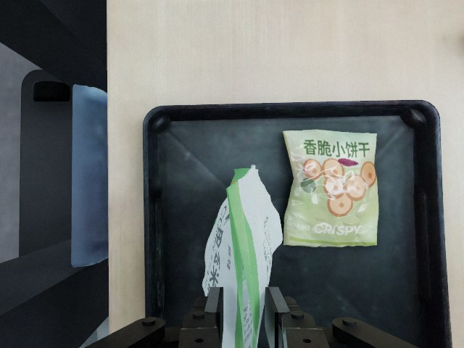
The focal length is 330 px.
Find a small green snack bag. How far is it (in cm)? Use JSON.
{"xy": [324, 175], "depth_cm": 30.8}
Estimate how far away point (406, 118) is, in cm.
33.0
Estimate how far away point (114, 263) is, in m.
0.333
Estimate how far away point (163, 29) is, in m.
0.344
